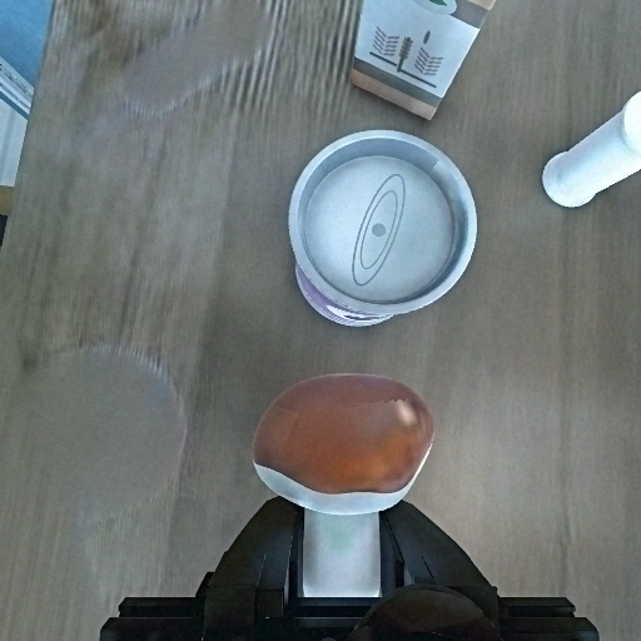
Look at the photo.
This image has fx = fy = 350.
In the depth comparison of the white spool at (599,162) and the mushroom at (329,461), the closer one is the mushroom.
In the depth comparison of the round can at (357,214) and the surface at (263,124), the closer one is the round can at (357,214).
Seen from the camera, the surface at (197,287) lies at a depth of 174 mm.
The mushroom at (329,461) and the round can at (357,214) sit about 82 mm from each other.
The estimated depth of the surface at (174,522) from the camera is 166 mm.
